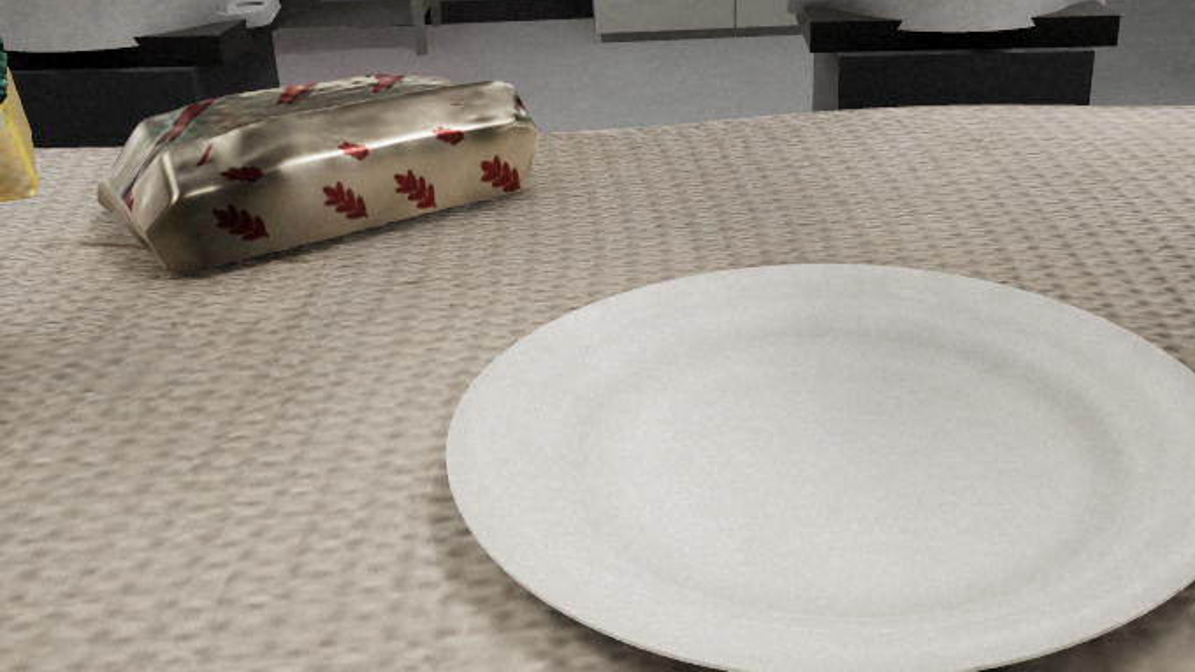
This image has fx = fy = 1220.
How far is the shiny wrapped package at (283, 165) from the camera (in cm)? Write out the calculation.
Physical size ~ 15.4 cm
Edges: (105, 208), (525, 107)
Size in pixels = sqrt((525 - 105)**2 + (208 - 107)**2) = 432 px
Depth = focal length * physical size / size in pixels = 1220 * 15.4 / 432 = 43.5 cm
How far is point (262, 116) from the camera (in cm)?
43.7
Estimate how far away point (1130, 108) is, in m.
0.548
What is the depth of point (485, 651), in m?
0.230
